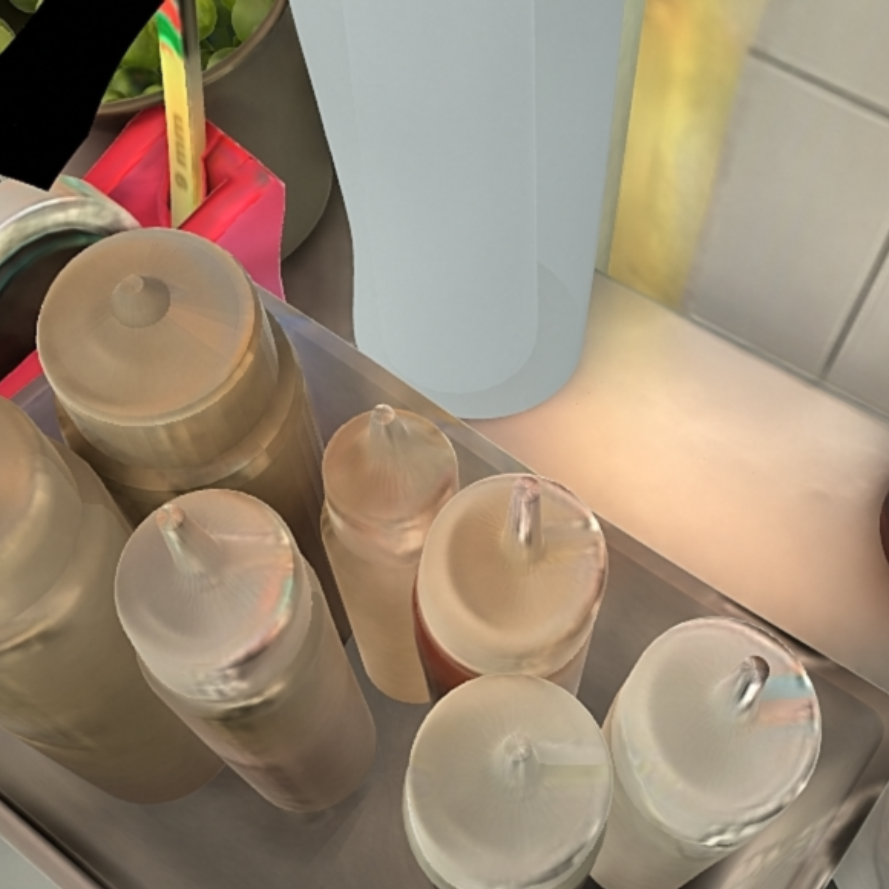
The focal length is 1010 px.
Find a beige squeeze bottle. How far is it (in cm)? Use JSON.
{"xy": [181, 580], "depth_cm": 22.9}
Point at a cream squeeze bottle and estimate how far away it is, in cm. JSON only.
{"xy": [734, 730], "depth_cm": 21.9}
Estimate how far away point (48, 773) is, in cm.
33.4
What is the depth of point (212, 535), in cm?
23.3
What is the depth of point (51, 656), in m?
0.243
